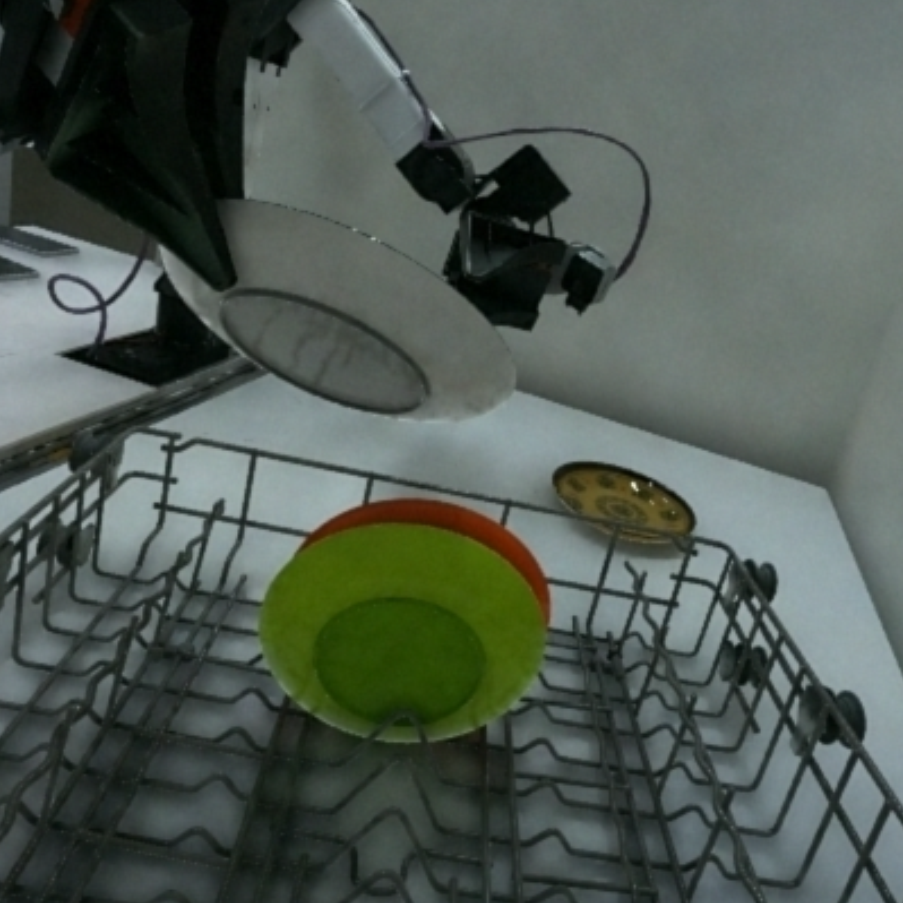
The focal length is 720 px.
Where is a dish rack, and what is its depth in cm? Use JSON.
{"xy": [815, 723], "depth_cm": 39.0}
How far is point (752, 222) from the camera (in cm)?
94.3
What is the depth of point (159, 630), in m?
0.42
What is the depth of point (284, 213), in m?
0.28
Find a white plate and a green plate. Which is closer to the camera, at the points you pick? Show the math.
White plate: pixel (320, 322), depth ~ 31.7 cm
Green plate: pixel (390, 612), depth ~ 35.9 cm
Compare the depths: 31.7 < 35.9
Closer: white plate
